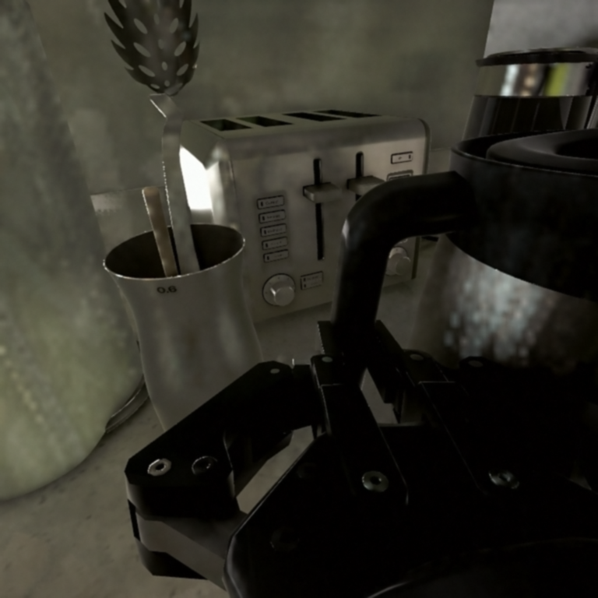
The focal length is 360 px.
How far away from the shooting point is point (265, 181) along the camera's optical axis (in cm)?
33.3

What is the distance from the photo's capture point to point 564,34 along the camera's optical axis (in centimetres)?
54.5

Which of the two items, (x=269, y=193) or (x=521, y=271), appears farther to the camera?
(x=269, y=193)

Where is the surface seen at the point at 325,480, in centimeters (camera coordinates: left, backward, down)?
(-0.6, -7.8, 4.0)

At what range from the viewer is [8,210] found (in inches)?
8.26

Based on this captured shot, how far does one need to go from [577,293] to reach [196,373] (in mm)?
186

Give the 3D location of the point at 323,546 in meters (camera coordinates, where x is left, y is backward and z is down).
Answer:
(-0.004, -0.064, 0.044)

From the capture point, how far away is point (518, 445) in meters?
0.110

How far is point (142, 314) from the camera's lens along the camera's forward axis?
20.1 centimetres

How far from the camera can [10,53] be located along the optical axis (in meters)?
0.194

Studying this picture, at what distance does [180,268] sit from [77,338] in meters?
0.096

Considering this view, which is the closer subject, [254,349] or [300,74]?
[254,349]

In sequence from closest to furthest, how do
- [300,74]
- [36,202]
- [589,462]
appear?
[589,462], [36,202], [300,74]

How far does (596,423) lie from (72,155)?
30.4 cm

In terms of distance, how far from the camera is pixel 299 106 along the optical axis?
59.8cm

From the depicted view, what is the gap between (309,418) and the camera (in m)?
0.122

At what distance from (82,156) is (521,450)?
616 millimetres

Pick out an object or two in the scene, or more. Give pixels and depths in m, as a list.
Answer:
- brown utensil handle (151, 191): 0.144 m
- slotted serving spoon (169, 14): 0.260 m
